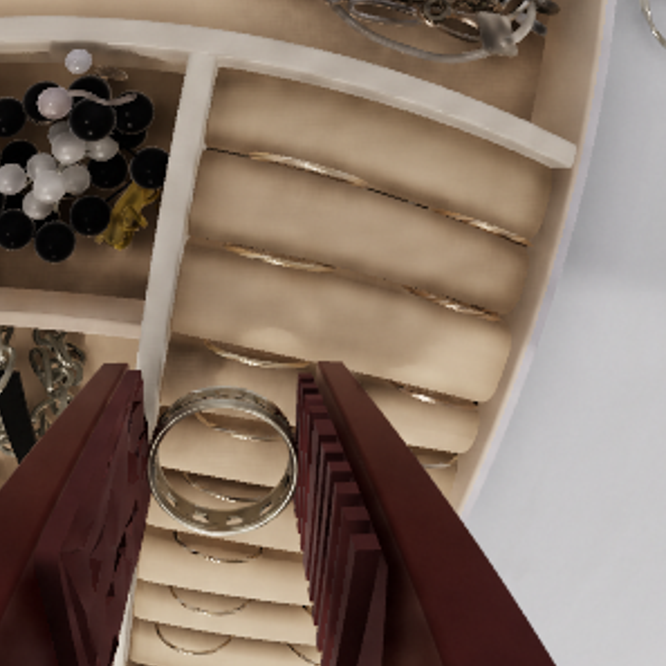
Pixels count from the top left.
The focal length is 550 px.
The camera is separated from the surface at x=310, y=144 by 3.5 in.
The range from the camera to the beaded jewelry near x=61, y=176 is 3.2 in.
Looking at the surface at x=283, y=247 and the surface at x=597, y=218, what sits nearer the lens is the surface at x=283, y=247.
Comparing the surface at x=563, y=530 with the surface at x=281, y=229, the object at greater depth is the surface at x=563, y=530.
Of the surface at x=189, y=380 and the surface at x=660, y=252, the one farther from the camera is the surface at x=660, y=252.
